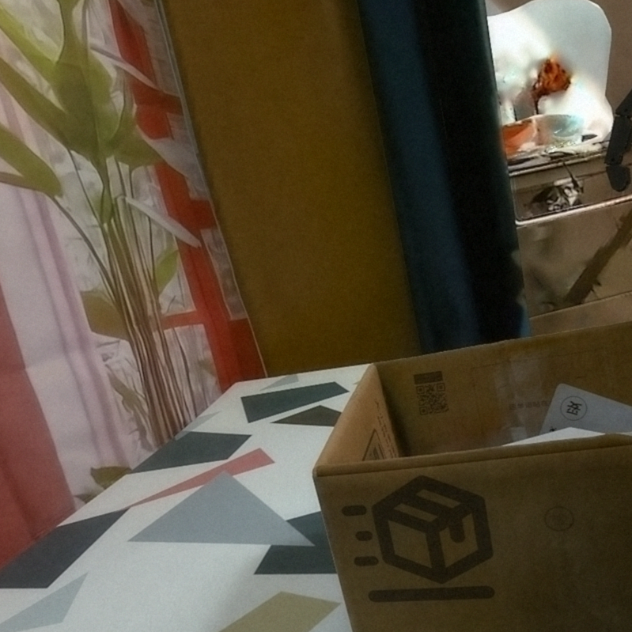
The brown cardboard box at (x=630, y=525) from the spot at pixel (x=382, y=134), distance?
A) 71 in
B) 16 in
C) 34 in
C
The brown cardboard box at (x=630, y=525) is how far from the camera?
A) 7 in
B) 3 in
C) 13 in
D) 2 in
A
Distance from the spot at pixel (x=499, y=222) to the spot at pixel (x=334, y=17)?
A) 17 in
B) 8 in
C) 11 in
A
Is the spot at pixel (x=499, y=222) farther from the camera than the spot at pixel (x=554, y=564), or is it the other way around?
A) the spot at pixel (x=499, y=222)
B) the spot at pixel (x=554, y=564)
A
Which is at a greater distance from the camera, the spot at pixel (x=543, y=417) or the spot at pixel (x=506, y=253)?
A) the spot at pixel (x=506, y=253)
B) the spot at pixel (x=543, y=417)
A
Give the depth of the spot at pixel (x=382, y=134) relative to the camera.
A) 19 in
B) 74 in
C) 38 in
C
